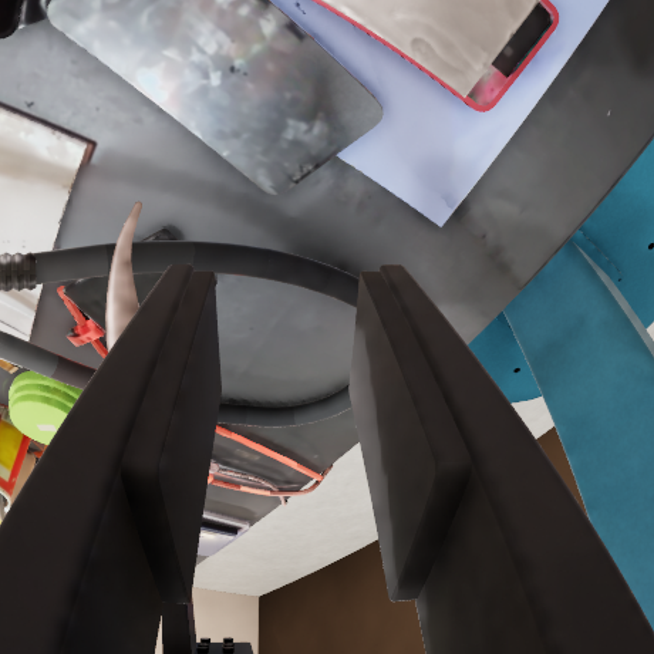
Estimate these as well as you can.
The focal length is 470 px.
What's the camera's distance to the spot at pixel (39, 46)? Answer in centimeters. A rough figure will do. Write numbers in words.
eighteen centimetres
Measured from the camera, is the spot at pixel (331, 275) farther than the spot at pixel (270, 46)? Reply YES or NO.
YES
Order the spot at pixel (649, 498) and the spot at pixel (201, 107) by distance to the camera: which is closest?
the spot at pixel (201, 107)
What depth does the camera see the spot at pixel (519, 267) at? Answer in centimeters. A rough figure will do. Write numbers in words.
thirty-one centimetres
